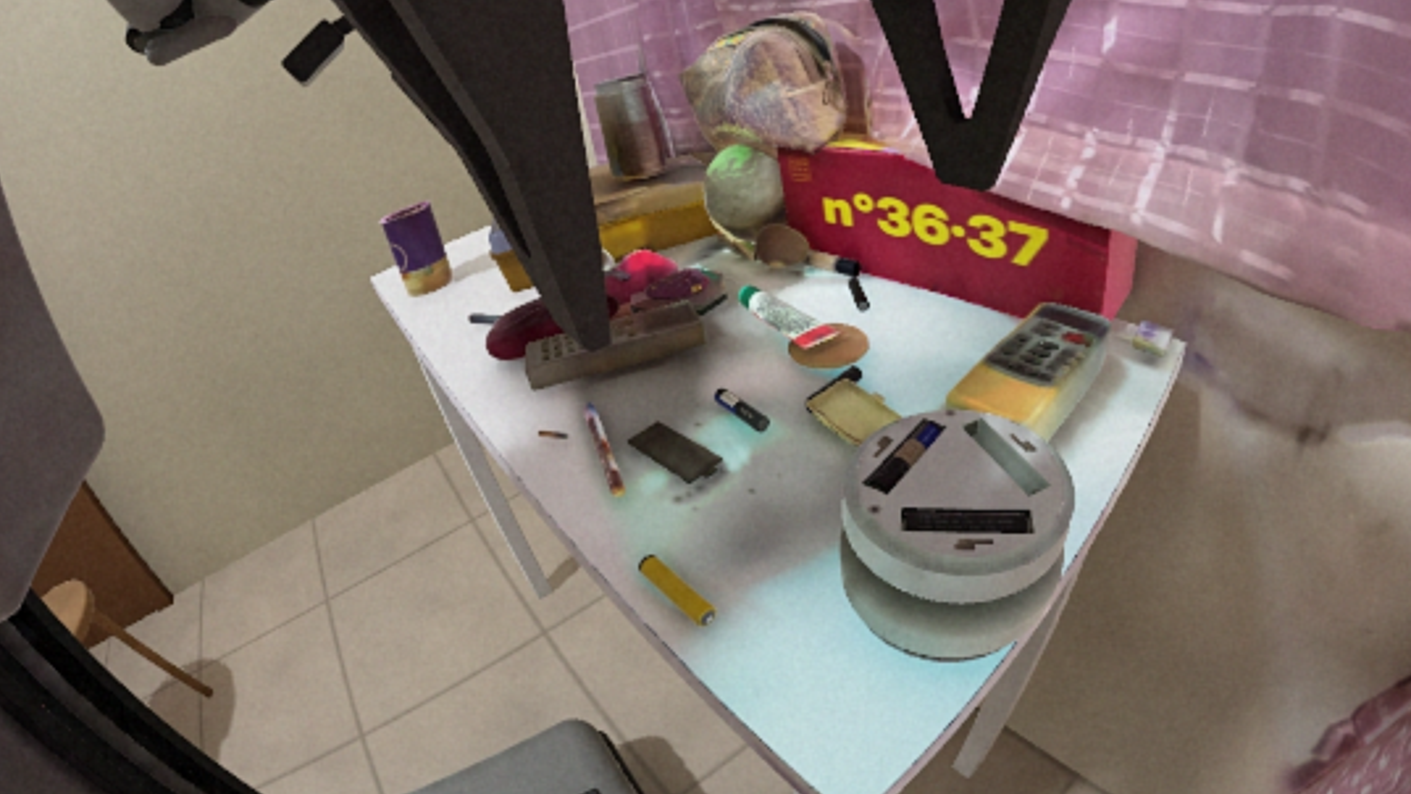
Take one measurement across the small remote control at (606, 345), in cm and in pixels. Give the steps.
True size: about 13.1 cm
Edge pixels: (525, 368), (701, 320)
Size in the image = sqrt((701 - 525)^2 + (368 - 320)^2) = 182 px
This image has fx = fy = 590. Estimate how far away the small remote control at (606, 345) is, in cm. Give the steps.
Distance = focal length * true size / size in the image = 590 * 13.1 / 182 = 42.5 cm
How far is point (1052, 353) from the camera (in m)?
0.283
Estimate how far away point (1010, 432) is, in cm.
21.3
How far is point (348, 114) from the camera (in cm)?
127.7
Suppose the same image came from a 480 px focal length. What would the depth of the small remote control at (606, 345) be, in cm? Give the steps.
Distance = focal length * true size / size in the image = 480 * 13.1 / 182 = 34.5 cm
